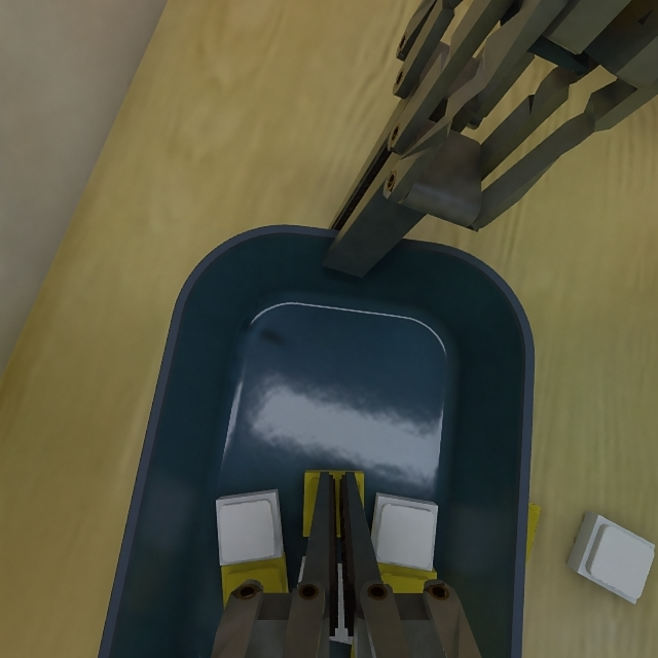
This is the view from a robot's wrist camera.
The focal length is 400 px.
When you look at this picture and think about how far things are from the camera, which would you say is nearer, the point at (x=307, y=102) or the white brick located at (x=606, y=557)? the white brick located at (x=606, y=557)
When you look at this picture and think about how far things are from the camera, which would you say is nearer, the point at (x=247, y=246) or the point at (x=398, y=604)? the point at (x=398, y=604)
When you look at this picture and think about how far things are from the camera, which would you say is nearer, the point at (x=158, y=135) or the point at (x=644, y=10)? the point at (x=644, y=10)
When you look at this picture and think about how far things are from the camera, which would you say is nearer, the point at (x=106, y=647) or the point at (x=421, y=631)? the point at (x=421, y=631)
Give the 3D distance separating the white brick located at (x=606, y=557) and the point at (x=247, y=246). around 9.3 in
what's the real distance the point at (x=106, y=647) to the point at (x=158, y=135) around 10.8 in
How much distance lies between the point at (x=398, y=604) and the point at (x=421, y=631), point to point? around 0.3 in
